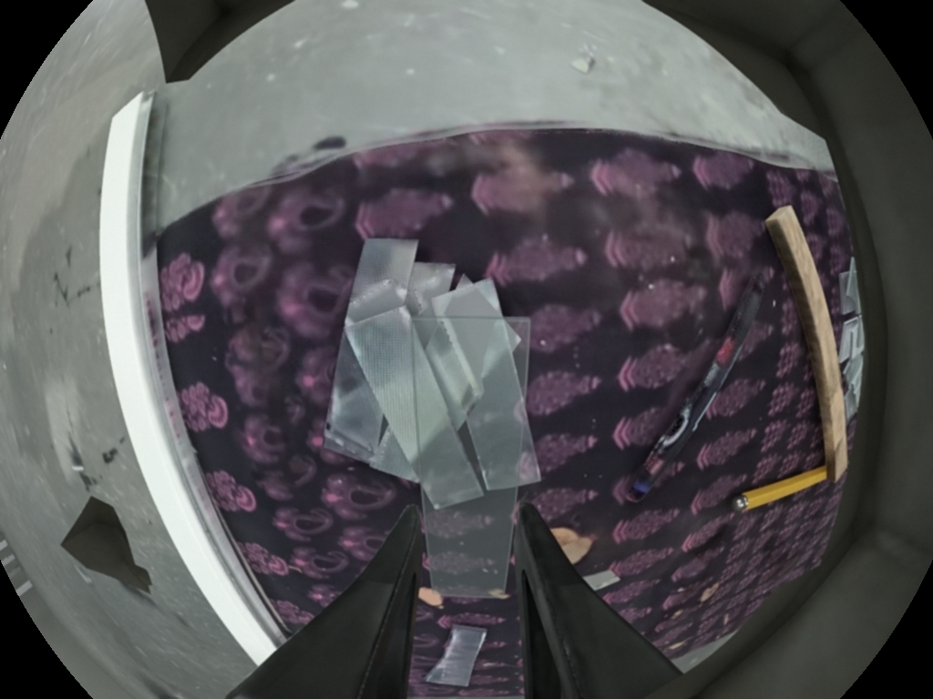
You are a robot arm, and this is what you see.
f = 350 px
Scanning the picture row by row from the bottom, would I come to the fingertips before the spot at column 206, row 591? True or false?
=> False.
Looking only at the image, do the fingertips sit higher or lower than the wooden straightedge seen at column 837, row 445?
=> In the image, the fingertips appear lower than the wooden straightedge seen at column 837, row 445.
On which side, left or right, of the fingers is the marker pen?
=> To line up with the marker pen, the gripper must shift right.
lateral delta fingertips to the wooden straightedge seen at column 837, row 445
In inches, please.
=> The lateral move that lines the hand up with the wooden straightedge is 10 inches right.
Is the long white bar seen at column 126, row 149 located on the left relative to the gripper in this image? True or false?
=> True.
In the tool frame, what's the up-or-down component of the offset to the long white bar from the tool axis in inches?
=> In the tool frame, the long white bar's up/down displacement from the approach line is 6 inches up.
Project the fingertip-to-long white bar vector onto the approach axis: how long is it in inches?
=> Along the tool axis, the long white bar sits beyond the tool tip by 4 inches.
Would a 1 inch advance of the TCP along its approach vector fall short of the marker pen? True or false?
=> True.
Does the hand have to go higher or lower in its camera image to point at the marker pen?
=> Aiming the end effector at the marker pen requires, in the camera image, a move up.
